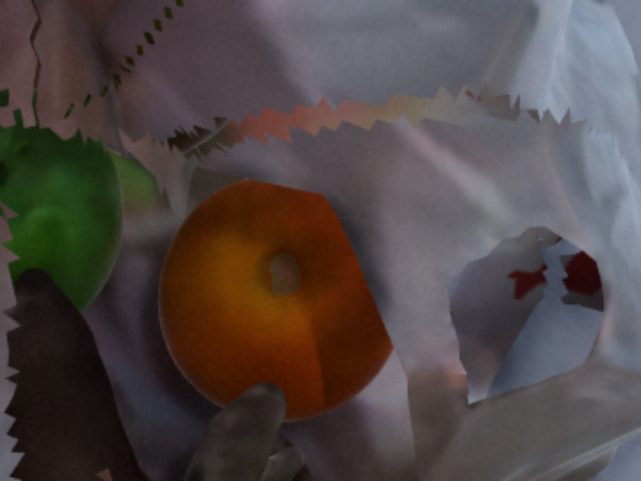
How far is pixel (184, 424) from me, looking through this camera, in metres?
About 1.030 meters from the camera.
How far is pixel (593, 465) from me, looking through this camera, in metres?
About 1.010 meters from the camera.
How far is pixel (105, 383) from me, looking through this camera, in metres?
About 0.966 meters from the camera.
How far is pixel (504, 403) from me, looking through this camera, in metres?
About 0.920 meters from the camera.
